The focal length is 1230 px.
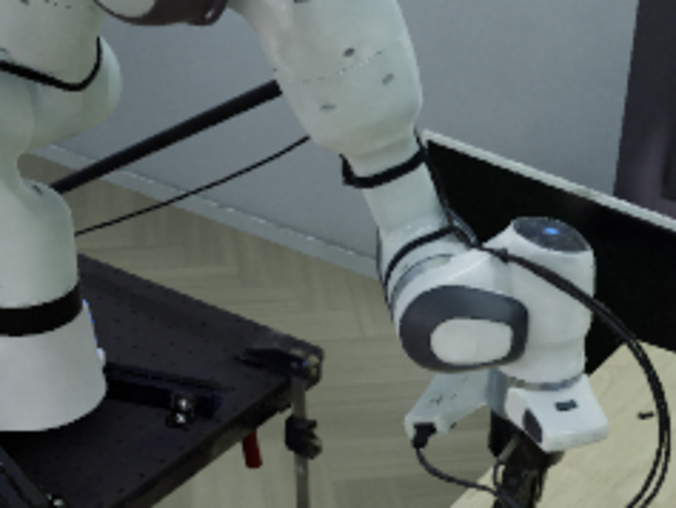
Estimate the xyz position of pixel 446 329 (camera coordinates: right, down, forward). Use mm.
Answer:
(92, 64, 1038)

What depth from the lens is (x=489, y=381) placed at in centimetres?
112.5

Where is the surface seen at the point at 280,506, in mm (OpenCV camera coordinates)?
(-113, 502, 2435)

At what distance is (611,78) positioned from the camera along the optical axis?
263.6 cm

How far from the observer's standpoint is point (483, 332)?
1039 millimetres

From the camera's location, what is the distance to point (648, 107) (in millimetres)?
2603

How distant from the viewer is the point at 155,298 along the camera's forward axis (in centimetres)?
160.4

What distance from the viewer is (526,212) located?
8.416 feet

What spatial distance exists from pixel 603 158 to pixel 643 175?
10.1 cm

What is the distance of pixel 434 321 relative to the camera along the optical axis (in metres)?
1.03

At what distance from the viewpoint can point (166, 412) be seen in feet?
4.51

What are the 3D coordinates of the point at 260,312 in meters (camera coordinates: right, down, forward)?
(-0.194, 0.149, 3.131)

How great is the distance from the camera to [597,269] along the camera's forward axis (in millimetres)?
2472
